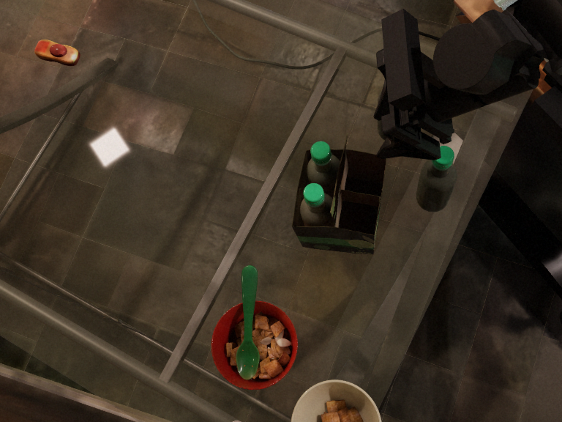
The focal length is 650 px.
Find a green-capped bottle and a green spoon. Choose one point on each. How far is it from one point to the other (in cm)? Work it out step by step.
Green-capped bottle: pixel (437, 188), depth ≈ 85.1 cm
Green spoon: pixel (254, 358), depth ≈ 90.5 cm
Difference across the image ≈ 33.7 cm
Depth difference = 90.5 − 85.1 = 5.4 cm
Total distance = √(difference across the image² + depth difference²) = √(33.7² + 5.4²) = 34.1 cm
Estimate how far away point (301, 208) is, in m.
0.865
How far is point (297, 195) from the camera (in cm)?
87.0
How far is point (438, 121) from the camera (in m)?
0.684
